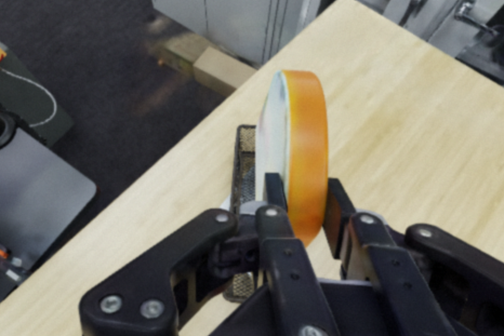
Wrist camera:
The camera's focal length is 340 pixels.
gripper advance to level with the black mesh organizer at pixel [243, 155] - 18.7 cm
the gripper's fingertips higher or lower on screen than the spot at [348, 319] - higher
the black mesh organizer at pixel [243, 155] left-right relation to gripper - left
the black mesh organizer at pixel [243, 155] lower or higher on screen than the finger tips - higher
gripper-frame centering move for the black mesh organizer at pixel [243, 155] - 3.2 cm left, 5.2 cm down
